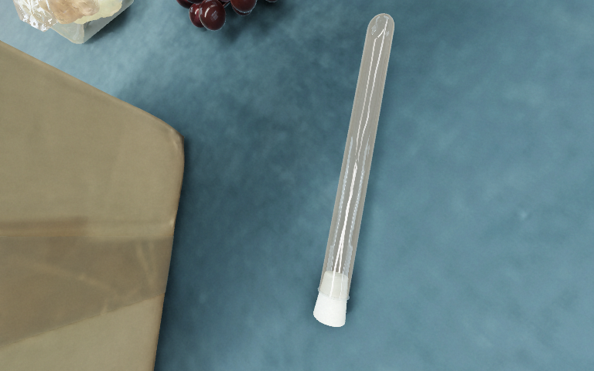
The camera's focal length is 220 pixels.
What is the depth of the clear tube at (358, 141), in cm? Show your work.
Actual size ~ 18.6 cm
Edge pixels: (332, 299), (380, 13)
Apparent size = sqrt((380 - 332)**2 + (299 - 13)**2) = 290 px
Distance from the camera = focal length * actual size / apparent size = 220 * 18.6 / 290 = 14.1 cm
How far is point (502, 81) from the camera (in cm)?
14.4
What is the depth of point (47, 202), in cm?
10.5
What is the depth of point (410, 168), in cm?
14.9
